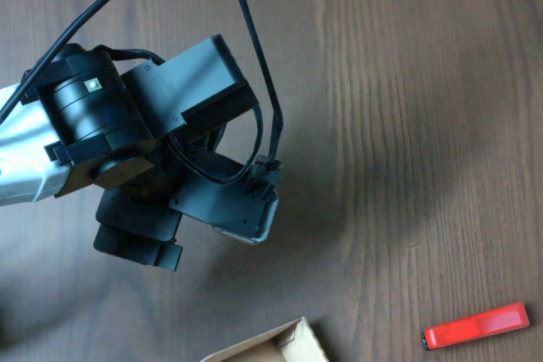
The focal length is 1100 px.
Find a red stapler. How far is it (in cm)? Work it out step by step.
Position in the image: (492, 319)
Endpoints: (421, 340), (525, 313)
Apparent span = √((525 − 421)² + (340 − 313)²) = 107 px
Real span ≈ 10.2 cm
Distance from the camera = focal length × real span / apparent span = 1100 × 10.2 / 107 = 104.9 cm
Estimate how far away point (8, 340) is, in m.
1.023
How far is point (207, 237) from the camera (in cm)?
106.3
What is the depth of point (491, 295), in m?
1.074
